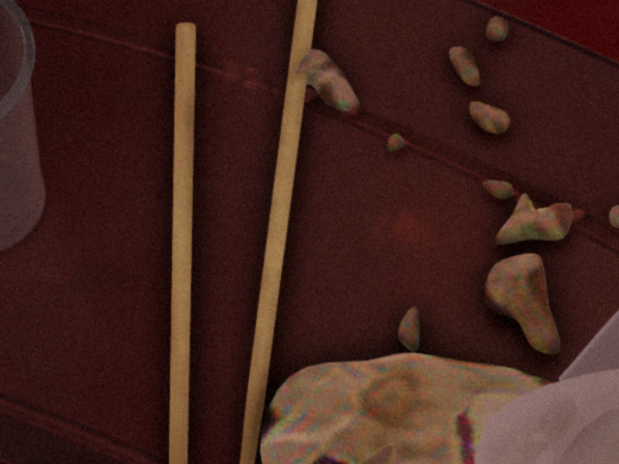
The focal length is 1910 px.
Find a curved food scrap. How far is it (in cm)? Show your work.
Pixel: (344, 97)
Edges: (304, 57), (353, 109)
Size in pixels = sqrt((353 - 304)^2 + (109 - 57)^2) = 71 px
Real size ≈ 2.6 cm
Distance = focal length * real size / size in pixels = 1910 * 2.6 / 71 = 69.9 cm
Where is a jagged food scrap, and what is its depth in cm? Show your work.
Pixel: (532, 225)
Edges: (509, 219), (572, 214)
Size in pixels = sqrt((572 - 509)^2 + (219 - 214)^2) = 63 px
Real size ≈ 2.2 cm
Distance = focal length * real size / size in pixels = 1910 * 2.2 / 63 = 66.7 cm
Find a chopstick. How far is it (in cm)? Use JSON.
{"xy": [184, 65], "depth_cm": 69.4}
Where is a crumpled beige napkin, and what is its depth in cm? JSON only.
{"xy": [396, 408], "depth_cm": 61.4}
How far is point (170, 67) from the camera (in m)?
0.703
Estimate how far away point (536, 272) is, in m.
0.640
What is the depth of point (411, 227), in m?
0.667
